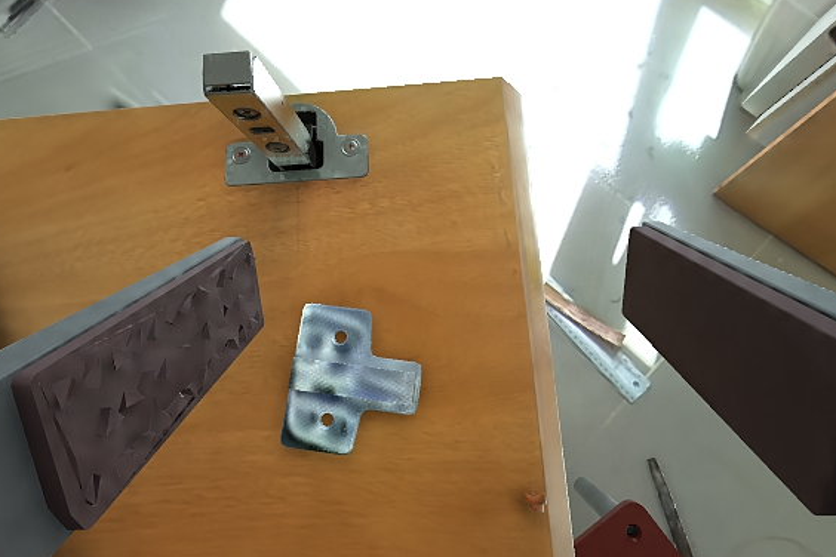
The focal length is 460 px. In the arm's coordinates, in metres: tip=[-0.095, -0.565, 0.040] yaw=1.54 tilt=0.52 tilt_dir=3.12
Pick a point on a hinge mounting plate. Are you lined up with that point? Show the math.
Hinge mounting plate: pixel (390, 384)
Spot straight below the gripper: (445, 318)
Error right in the image ≈ -0.021 m
Error up in the image ≈ -0.025 m
Image right, in the arm's axes = (cos(yaw), sin(yaw)) = (cos(1.54), sin(1.54)) = (0.031, 1.000)
Image up, in the arm's axes = (-sin(yaw), cos(yaw)) = (-1.000, 0.031)
Move = error right · image right + error up · image up = -0.021 · (0.031, 1.000) + (-0.025) · (-1.000, 0.031) = (0.024, -0.022) m
Goal = tip + move = (-0.095, -0.565) + (0.024, -0.022) = (-0.071, -0.587) m
Length of the move = √(0.024² + (-0.022)²) = 0.033 m
Lined up (within 0.02 m)? 0.033 ≥ 0.02, so no
